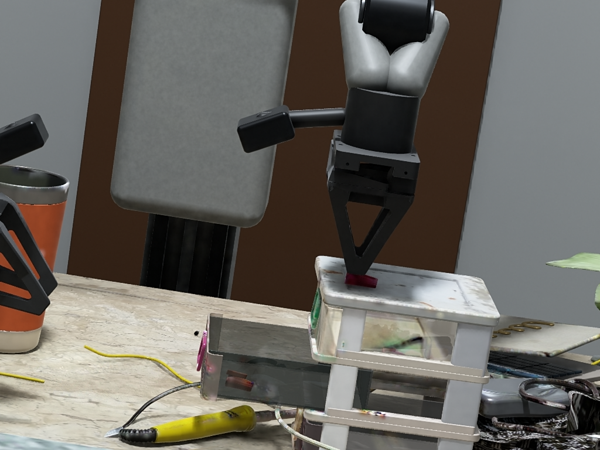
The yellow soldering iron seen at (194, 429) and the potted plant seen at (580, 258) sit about 35 cm from each other.
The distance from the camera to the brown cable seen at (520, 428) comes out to 162 cm.
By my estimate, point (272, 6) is 201 cm from the camera.
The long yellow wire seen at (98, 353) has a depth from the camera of 175 cm.
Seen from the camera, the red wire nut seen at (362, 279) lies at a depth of 153 cm.
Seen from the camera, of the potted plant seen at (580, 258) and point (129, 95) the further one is point (129, 95).
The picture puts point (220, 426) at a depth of 159 cm.
